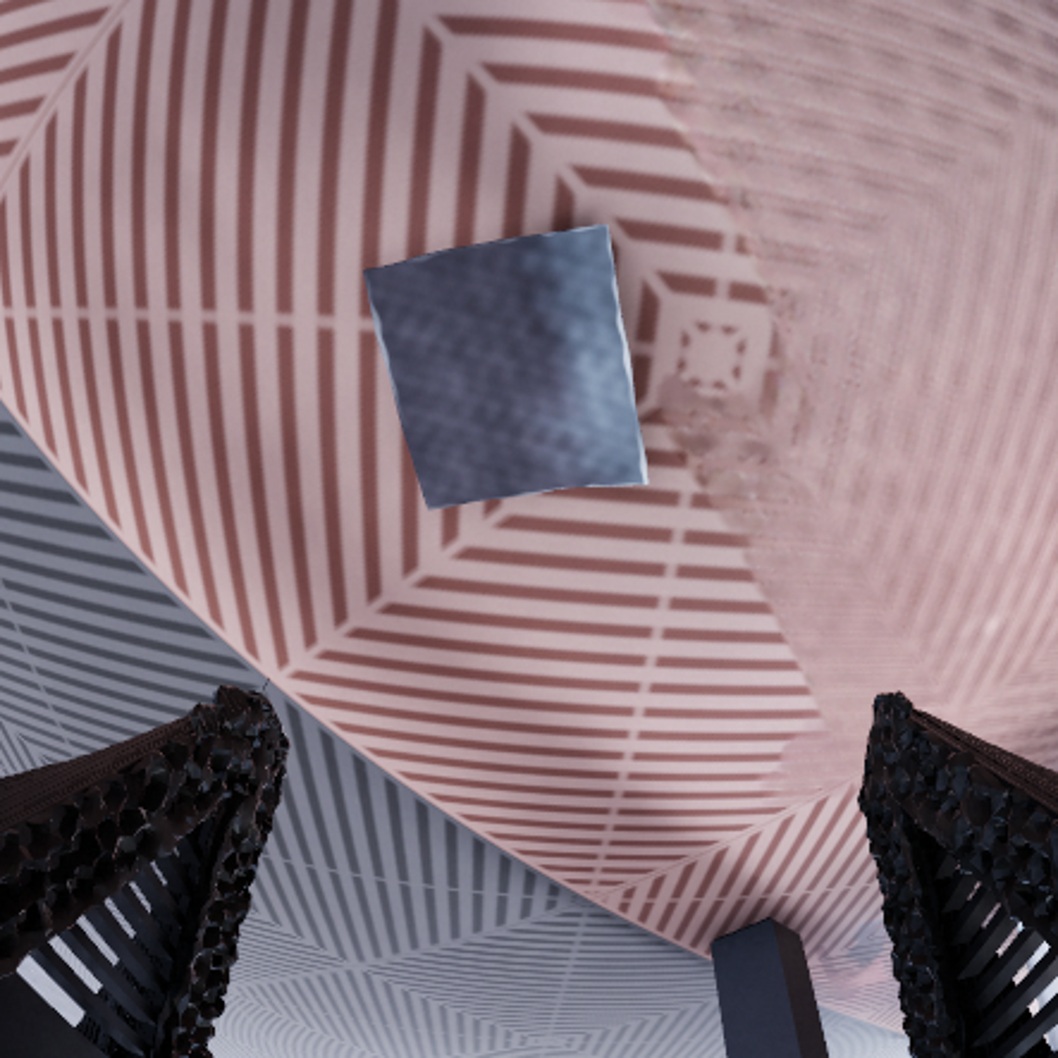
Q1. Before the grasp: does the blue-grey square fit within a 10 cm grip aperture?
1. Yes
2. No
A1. 1

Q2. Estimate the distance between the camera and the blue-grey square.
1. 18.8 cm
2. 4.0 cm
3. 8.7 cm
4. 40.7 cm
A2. 1

